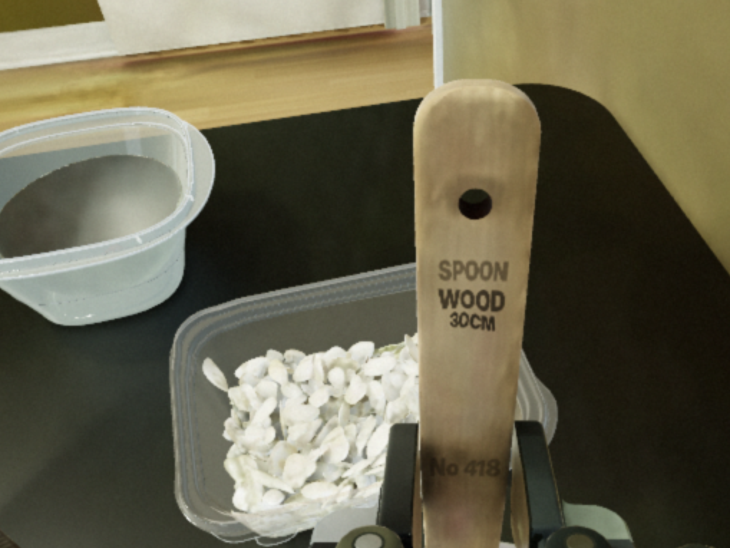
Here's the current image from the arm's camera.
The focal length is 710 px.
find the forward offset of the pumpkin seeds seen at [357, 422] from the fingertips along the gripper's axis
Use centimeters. 20.9 centimetres
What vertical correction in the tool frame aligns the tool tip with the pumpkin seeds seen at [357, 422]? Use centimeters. Down: 12.8 centimetres
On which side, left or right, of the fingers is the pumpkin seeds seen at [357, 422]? Left
